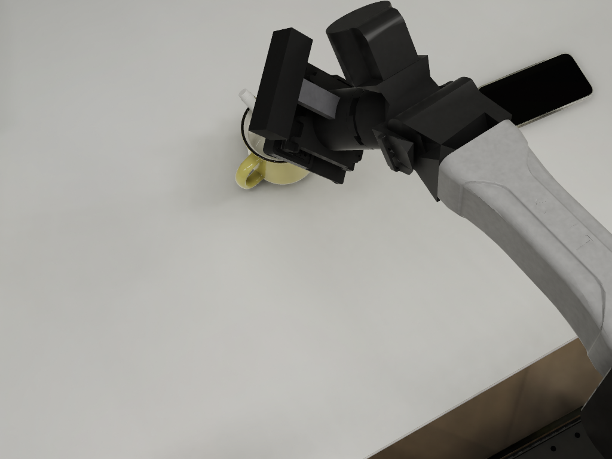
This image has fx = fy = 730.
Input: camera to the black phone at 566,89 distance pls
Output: 38.6 in
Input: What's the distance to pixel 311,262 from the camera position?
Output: 35.8 in
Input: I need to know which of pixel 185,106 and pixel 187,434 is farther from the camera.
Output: Pixel 185,106
